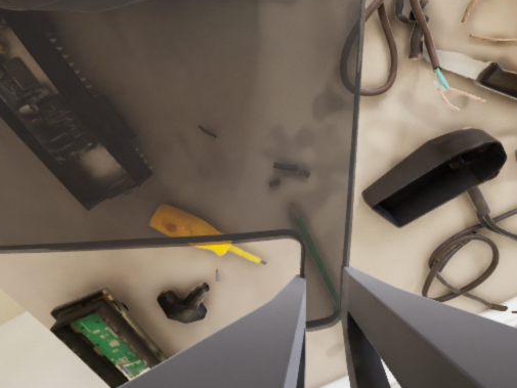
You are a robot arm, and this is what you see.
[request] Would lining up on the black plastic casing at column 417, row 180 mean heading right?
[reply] yes
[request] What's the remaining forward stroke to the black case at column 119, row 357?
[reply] 17.9 cm
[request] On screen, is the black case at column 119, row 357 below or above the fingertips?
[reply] below
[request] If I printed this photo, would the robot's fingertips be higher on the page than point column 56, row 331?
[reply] yes
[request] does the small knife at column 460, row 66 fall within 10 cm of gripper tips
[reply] no
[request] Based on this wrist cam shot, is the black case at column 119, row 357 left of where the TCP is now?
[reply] yes
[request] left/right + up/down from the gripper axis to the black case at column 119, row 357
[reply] left 19.2 cm / down 19.2 cm
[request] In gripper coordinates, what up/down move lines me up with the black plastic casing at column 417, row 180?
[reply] down 1.2 cm
